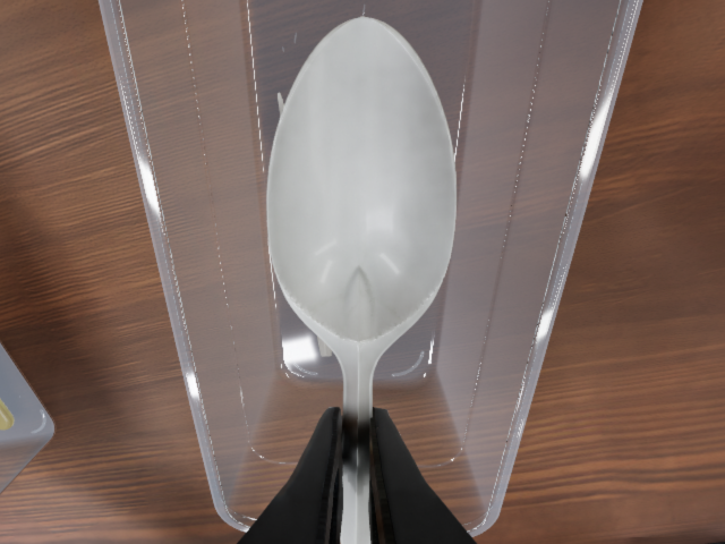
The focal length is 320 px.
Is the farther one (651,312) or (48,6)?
(651,312)

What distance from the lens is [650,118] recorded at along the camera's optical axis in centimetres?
18.4

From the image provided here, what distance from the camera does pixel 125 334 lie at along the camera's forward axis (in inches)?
8.64

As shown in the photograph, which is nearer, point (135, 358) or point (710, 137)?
point (710, 137)

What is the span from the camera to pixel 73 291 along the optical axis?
20.6cm

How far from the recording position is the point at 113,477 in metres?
0.272

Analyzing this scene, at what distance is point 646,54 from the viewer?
0.568 ft

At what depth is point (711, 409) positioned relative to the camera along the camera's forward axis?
10.33 inches

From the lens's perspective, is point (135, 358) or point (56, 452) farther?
point (56, 452)

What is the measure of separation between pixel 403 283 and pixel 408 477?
0.038 metres

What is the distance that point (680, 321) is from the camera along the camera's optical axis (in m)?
0.232

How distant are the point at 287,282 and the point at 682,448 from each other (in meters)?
0.370

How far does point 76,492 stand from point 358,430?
0.374 meters

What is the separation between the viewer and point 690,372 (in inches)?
9.79

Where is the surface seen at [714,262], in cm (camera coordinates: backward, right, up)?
(-21.7, 21.9, 0.6)

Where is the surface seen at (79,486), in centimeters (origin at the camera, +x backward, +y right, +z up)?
(-27.5, -26.5, -19.9)

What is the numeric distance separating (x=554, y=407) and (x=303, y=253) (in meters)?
0.269

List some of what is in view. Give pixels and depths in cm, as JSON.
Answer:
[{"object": "white spoon", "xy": [365, 117], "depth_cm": 5.6}]
